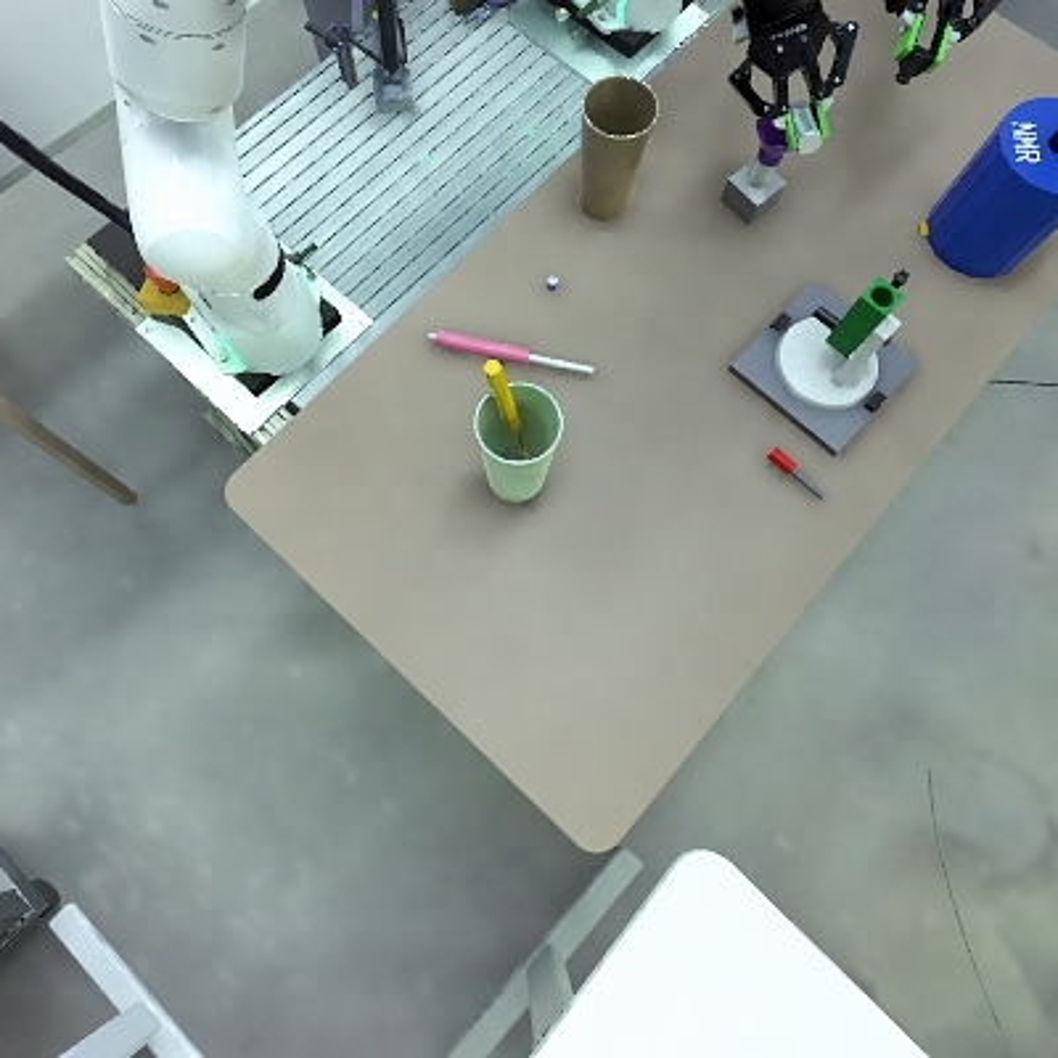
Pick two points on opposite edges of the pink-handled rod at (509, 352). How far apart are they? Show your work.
True span ≈ 20.9 cm
Opposite edges: (428, 336), (592, 370)
Apparent span = √((592 - 428)² + (370 - 336)²) = 167 px
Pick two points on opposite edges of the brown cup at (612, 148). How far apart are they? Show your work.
True span ≈ 7.8 cm
Opposite edges: (579, 145), (645, 151)
Apparent span = √((645 - 579)² + (151 - 145)²) = 66 px
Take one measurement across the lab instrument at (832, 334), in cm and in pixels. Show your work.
True span ≈ 16.9 cm
Opposite edges: (794, 299), (893, 390)
Apparent span = √((893 - 794)² + (390 - 299)²) = 134 px
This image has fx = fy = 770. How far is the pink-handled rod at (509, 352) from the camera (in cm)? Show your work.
Depth = focal length × true span / apparent span = 770 × 20.9 / 167 = 96.4 cm
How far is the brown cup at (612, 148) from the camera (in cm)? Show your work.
Depth = focal length × true span / apparent span = 770 × 7.8 / 66 = 91.0 cm
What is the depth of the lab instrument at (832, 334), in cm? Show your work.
Depth = focal length × true span / apparent span = 770 × 16.9 / 134 = 97.1 cm
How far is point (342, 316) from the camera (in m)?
1.160
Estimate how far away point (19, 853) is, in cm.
163.7
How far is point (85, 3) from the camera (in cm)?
114.7
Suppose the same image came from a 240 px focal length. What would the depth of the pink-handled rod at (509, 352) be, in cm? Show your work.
Depth = focal length × true span / apparent span = 240 × 20.9 / 167 = 30.0 cm
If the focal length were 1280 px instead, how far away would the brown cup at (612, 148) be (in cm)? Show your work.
Depth = focal length × true span / apparent span = 1280 × 7.8 / 66 = 151.3 cm
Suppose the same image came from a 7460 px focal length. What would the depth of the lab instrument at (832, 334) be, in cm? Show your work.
Depth = focal length × true span / apparent span = 7460 × 16.9 / 134 = 940.9 cm
